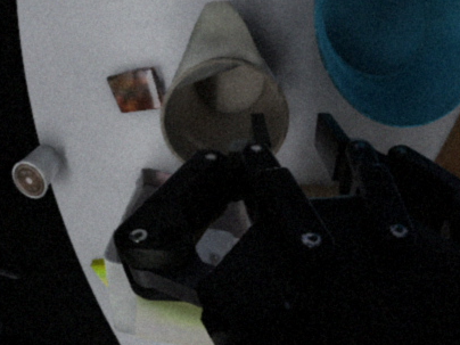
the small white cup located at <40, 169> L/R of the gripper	left
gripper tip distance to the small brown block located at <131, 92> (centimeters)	16.7
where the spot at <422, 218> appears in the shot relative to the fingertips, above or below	below
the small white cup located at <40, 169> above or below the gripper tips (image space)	below
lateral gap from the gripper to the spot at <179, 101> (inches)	2.8 left
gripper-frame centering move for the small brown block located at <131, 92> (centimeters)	12.5 left, then 1.5 down
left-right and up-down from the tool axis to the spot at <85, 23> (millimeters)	171 left, then 53 up
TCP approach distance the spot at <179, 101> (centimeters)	6.1
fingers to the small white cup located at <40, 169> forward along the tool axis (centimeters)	7.9
